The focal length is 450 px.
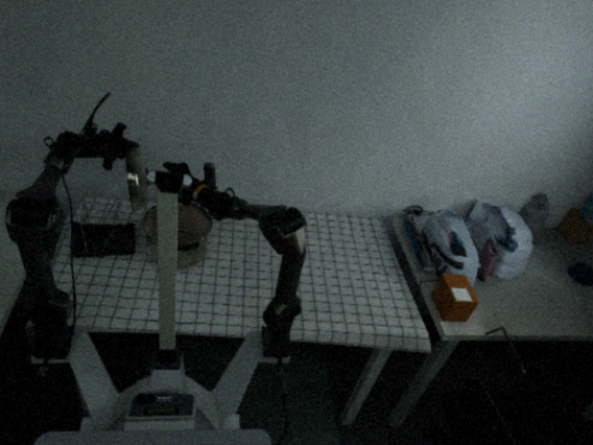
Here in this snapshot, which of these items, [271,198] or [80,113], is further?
[271,198]

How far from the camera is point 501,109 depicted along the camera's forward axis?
1.656 metres

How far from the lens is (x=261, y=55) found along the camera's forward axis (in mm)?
1418

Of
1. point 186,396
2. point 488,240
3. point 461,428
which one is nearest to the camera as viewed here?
point 186,396

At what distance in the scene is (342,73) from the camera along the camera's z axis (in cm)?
149.0

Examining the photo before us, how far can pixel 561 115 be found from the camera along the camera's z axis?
1706 mm

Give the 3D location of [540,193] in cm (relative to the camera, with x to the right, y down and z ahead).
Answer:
(103.9, -12.3, 193.2)

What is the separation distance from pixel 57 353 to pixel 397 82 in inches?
51.68

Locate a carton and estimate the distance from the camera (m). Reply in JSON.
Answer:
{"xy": [572, 219], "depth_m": 2.022}

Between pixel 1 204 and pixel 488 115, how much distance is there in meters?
1.778

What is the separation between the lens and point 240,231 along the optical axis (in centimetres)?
169.6

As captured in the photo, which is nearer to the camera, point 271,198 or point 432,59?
point 432,59

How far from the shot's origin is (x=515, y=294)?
1.711 m

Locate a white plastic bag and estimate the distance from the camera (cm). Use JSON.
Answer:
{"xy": [451, 246], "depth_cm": 160.5}

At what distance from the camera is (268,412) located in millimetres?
1962

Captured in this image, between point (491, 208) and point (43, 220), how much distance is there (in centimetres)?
156.0

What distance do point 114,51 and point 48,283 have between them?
0.730m

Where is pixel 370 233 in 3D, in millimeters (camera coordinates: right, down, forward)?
(298, 44, 1828)

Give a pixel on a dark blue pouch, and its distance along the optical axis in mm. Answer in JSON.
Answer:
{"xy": [582, 271], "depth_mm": 1831}

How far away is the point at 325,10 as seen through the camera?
53.30 inches
